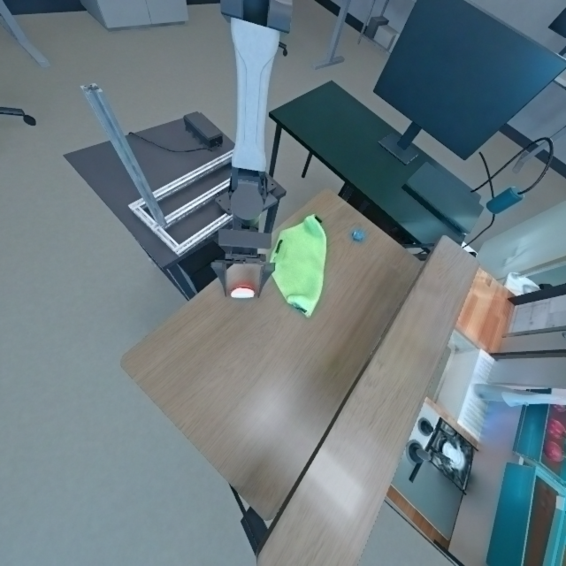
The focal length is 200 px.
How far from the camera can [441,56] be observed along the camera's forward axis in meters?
0.795

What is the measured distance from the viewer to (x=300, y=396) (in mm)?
465

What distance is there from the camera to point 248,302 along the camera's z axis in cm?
52.4

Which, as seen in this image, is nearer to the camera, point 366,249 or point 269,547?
point 269,547

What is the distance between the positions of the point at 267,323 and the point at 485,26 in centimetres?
123.1

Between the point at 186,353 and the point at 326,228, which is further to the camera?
the point at 326,228

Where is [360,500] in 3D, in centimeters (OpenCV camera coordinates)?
(11.9, 33.3, 31.2)

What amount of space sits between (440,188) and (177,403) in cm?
133.1

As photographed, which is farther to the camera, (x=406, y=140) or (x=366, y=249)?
(x=406, y=140)

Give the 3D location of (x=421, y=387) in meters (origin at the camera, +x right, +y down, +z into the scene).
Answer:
(0.271, 0.206, 0.399)

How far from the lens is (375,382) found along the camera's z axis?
0.385 metres

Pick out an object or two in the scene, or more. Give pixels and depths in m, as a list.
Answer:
- green cloth (298, 264): 0.595 m

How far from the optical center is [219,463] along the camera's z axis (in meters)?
0.392

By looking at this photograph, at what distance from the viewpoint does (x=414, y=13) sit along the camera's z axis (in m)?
0.779

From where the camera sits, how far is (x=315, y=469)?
1.036 feet

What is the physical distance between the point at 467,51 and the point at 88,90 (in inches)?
47.47

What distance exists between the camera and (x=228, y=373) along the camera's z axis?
0.454 meters

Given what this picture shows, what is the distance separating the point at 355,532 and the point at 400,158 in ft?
4.421
